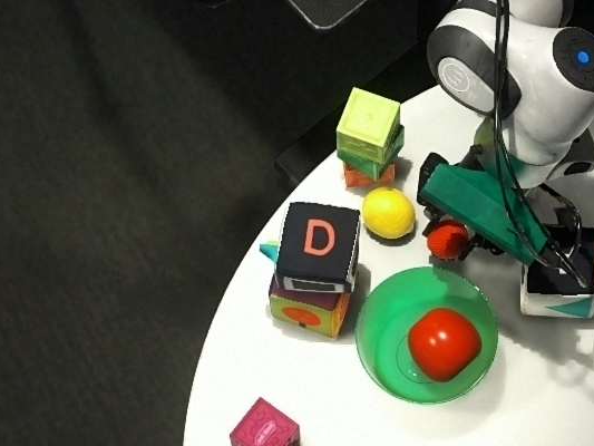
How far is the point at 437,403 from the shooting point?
272.0 centimetres

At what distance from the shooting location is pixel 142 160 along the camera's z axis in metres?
3.708

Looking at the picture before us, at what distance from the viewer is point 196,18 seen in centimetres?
378.1

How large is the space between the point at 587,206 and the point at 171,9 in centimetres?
108.0

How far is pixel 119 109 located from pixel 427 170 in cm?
109.5

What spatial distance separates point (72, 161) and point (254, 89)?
0.917 ft

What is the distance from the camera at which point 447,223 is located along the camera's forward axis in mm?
2780

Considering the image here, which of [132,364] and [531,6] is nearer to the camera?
[531,6]

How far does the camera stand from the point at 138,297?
3.637 m

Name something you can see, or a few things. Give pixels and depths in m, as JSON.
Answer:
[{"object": "red fruit", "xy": [435, 340], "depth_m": 2.751}, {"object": "red ball", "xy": [446, 234], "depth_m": 2.774}, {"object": "light green block", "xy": [376, 131], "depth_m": 2.745}, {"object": "yellow fruit", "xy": [382, 217], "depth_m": 2.829}, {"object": "box", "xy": [303, 249], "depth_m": 2.703}]

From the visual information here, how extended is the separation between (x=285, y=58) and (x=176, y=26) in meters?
0.167

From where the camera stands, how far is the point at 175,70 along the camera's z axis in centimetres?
375.4

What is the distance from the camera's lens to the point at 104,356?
360.9 cm

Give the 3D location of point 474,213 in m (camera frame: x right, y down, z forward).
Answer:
(0.177, -0.009, 2.608)

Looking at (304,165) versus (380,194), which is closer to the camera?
(380,194)

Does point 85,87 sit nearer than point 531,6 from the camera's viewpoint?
No

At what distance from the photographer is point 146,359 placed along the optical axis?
11.827ft

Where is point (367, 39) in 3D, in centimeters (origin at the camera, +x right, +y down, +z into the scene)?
(10.1, -26.5, 376.1)
